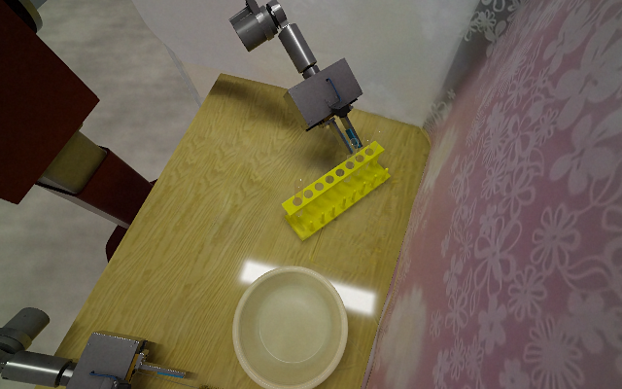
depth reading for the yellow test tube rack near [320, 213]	72.1 cm.
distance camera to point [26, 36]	46.8 cm.
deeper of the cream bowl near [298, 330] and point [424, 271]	The cream bowl near [298, 330].
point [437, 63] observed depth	63.9 cm.
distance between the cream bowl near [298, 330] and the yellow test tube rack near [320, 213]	27.4 cm.
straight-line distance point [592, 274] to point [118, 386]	63.3 cm.
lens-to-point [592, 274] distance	16.6 cm.
